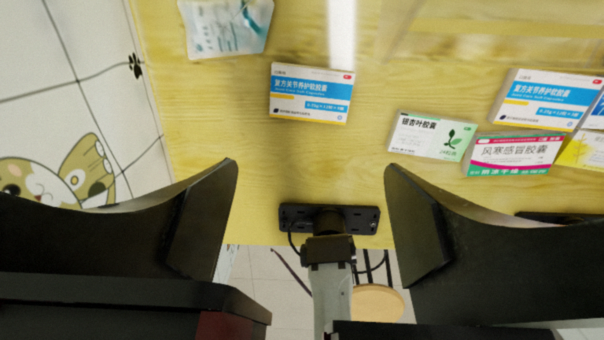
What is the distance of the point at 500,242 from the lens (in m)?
0.06

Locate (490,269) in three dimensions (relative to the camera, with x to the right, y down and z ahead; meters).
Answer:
(0.047, 0.025, 0.065)

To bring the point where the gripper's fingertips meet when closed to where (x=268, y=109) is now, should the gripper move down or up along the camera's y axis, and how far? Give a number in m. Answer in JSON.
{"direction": "up", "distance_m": 0.093}

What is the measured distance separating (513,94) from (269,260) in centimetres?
157.2

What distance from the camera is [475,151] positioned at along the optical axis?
0.43m

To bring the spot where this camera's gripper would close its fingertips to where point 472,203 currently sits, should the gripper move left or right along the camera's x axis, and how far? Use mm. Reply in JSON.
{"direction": "right", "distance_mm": 54}

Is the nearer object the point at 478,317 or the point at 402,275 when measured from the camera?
the point at 478,317

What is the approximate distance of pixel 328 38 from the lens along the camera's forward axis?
370 millimetres

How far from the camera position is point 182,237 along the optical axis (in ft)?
0.31

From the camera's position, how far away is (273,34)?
1.215 ft

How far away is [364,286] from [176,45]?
1.06 meters

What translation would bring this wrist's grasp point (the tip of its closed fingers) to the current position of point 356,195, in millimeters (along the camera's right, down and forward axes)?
(102, 55, 359)

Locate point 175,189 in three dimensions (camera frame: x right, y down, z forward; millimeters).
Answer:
(-49, 7, 101)

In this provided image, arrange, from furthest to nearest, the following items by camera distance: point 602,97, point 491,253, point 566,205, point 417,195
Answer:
point 566,205
point 602,97
point 417,195
point 491,253

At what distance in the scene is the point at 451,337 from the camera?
0.07 meters

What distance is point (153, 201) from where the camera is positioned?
8.9 centimetres

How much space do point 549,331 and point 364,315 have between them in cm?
125.4

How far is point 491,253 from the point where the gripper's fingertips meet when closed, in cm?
9.6

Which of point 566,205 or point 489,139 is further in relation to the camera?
point 566,205

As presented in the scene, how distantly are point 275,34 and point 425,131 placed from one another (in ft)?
0.89

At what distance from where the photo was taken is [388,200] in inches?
5.64

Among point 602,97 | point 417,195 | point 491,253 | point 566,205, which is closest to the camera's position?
point 491,253

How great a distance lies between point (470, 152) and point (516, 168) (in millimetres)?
85

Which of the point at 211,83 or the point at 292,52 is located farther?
the point at 211,83

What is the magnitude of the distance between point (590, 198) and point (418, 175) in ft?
1.07

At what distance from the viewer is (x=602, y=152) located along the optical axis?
0.42 metres

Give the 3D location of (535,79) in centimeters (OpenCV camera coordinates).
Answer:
(32.9, -12.8, 36.7)
